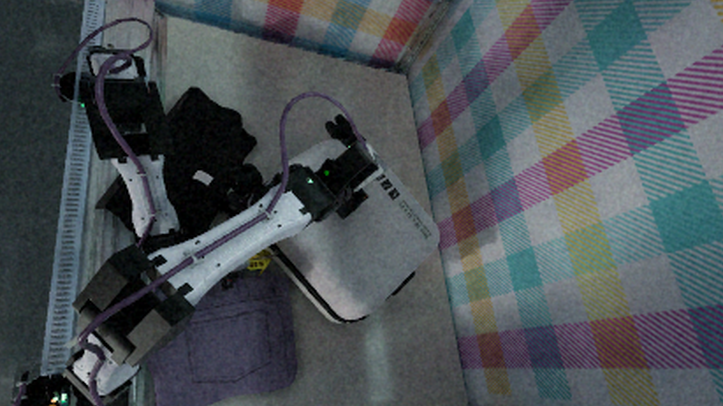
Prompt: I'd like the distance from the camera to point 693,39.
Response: 0.481 meters

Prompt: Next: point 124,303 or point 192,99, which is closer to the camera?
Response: point 124,303

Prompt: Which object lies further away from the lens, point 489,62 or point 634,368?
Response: point 489,62

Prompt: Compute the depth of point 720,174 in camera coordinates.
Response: 0.436 meters

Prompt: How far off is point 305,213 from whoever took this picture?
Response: 0.500 meters

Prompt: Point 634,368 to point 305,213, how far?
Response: 0.603 meters

